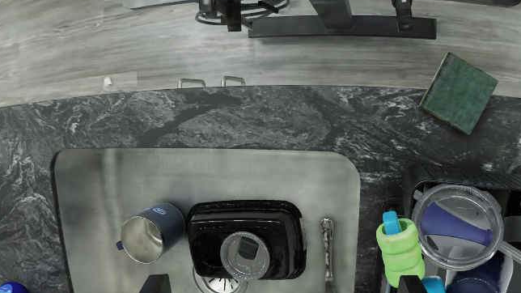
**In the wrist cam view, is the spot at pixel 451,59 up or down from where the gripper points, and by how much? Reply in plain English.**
Offset is 10.4 cm up.

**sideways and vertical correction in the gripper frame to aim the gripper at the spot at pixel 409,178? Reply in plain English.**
It's 12.9 cm right and 2.5 cm down in the gripper's frame.

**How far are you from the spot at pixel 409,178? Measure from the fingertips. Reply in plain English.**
28.3 cm, roughly.

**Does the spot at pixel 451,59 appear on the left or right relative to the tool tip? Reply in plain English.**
Right.

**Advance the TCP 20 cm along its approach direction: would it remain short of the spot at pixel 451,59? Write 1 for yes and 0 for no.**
1

